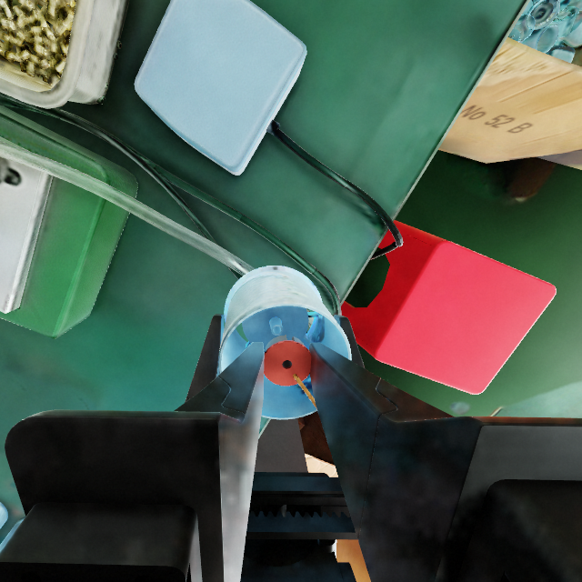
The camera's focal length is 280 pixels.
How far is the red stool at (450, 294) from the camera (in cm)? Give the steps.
Real span: about 25.5 cm
Endpoints: (417, 374), (469, 249)
Span in pixels = sqrt((469 - 417)^2 + (374 - 249)^2) = 135 px
Distance = focal length * real span / span in pixels = 280 * 25.5 / 135 = 52.9 cm
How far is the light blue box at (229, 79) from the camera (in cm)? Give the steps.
Real span: about 8.3 cm
Endpoints: (158, 28), (276, 113)
Span in pixels = sqrt((276 - 158)^2 + (113 - 28)^2) = 145 px
Distance = focal length * real span / span in pixels = 280 * 8.3 / 145 = 16.0 cm
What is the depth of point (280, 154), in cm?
20.6
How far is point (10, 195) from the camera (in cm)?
16.1
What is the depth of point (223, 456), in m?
0.039
